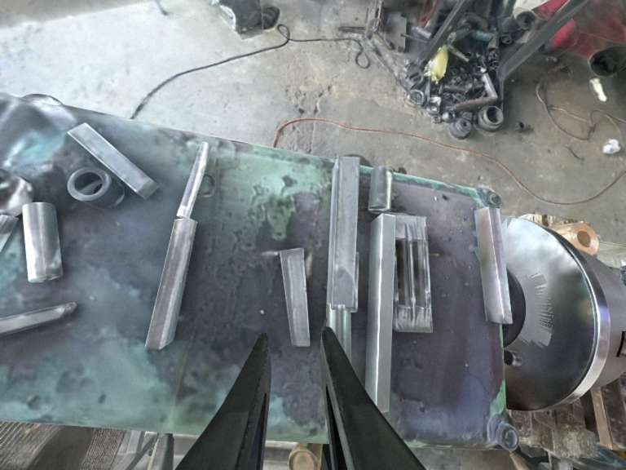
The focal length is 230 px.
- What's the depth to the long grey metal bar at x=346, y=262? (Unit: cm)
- About 13.0 cm.
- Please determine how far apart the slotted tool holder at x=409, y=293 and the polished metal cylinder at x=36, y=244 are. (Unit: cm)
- About 19.8 cm.
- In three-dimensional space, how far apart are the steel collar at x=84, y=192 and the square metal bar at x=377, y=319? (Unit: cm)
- About 17.4 cm.
